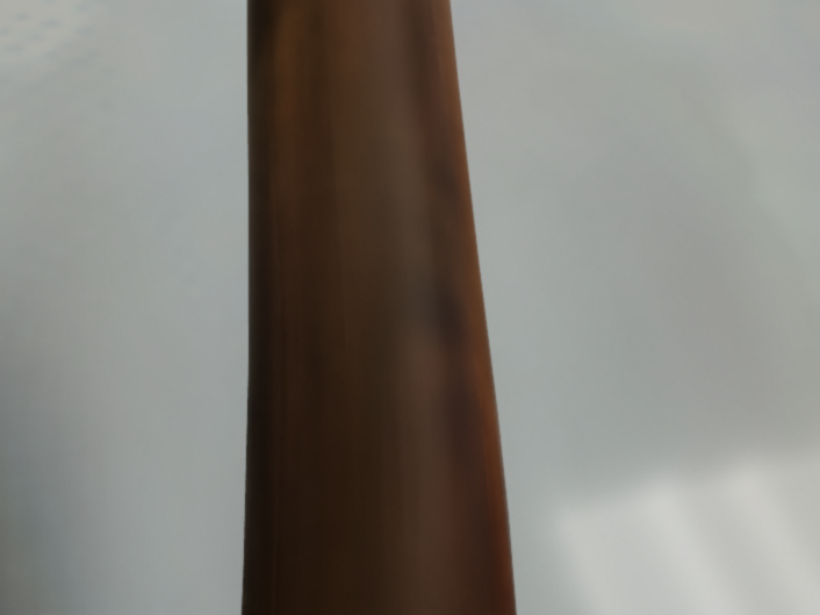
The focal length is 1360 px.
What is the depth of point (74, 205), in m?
0.18
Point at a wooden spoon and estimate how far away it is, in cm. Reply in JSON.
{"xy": [340, 37], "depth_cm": 8.2}
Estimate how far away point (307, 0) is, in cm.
8.4
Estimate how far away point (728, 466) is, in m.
0.15
